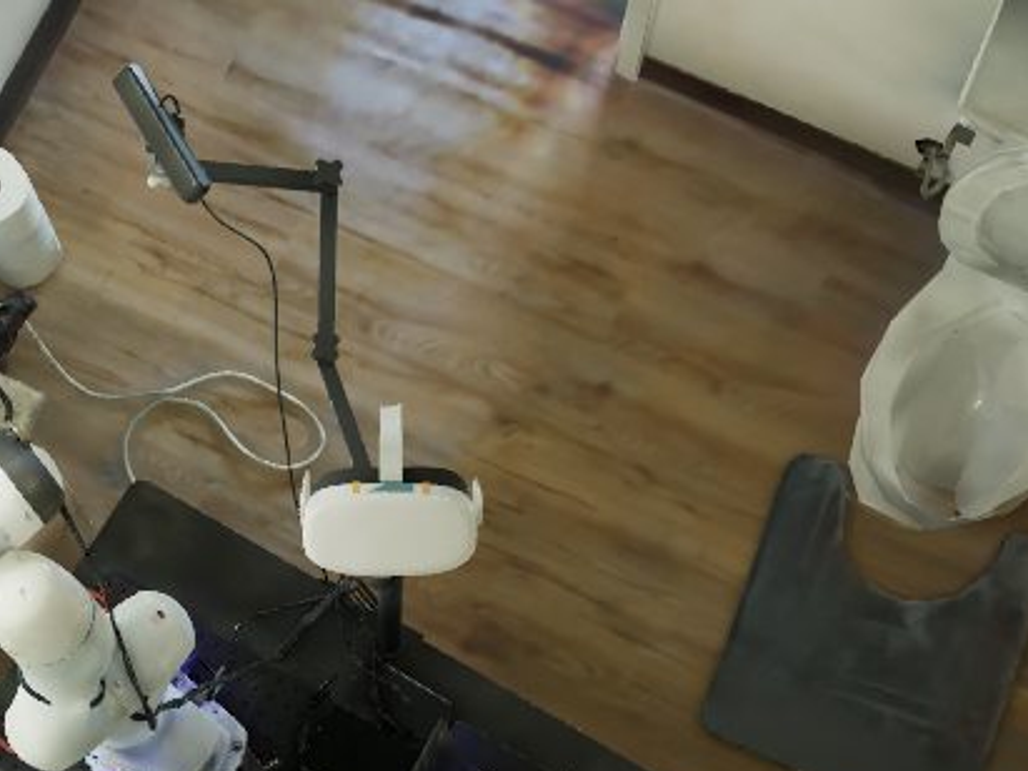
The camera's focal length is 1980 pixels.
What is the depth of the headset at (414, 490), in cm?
214.7
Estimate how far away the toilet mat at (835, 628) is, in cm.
357.4
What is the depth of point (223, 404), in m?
3.687
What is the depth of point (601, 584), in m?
3.630
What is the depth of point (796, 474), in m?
3.685
